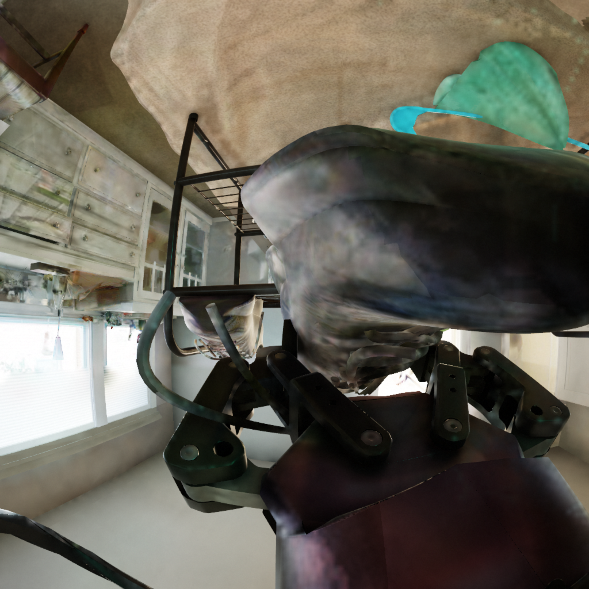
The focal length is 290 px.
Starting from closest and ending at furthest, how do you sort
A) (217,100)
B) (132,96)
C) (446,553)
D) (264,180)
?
(446,553), (264,180), (217,100), (132,96)

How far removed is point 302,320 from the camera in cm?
11.7

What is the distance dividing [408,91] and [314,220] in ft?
1.485

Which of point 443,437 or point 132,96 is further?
point 132,96

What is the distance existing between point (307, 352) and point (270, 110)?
44.4cm

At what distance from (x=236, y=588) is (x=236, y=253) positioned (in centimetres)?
167.6

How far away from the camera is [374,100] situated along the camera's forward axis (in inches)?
15.22

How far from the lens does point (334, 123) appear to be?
18.13 inches

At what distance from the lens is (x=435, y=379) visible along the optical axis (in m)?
0.097

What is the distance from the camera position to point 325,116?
0.439 metres

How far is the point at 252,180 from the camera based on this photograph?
0.287 feet

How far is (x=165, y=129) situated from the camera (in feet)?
1.460

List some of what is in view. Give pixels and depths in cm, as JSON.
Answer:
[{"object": "drawer", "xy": [119, 227], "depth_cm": 166.2}, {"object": "furniture", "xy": [35, 95], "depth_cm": 50.0}, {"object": "black metal rack", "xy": [248, 289], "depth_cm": 36.5}, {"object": "blue plastic clothes hanger", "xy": [404, 119], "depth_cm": 35.1}]

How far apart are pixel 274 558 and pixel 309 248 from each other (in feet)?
6.462

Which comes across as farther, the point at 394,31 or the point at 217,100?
the point at 217,100

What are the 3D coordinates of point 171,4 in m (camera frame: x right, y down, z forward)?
(-0.142, -0.334, 0.191)

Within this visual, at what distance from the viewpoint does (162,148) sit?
64.27 inches

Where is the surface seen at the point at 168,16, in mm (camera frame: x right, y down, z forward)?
(-150, -332, 207)
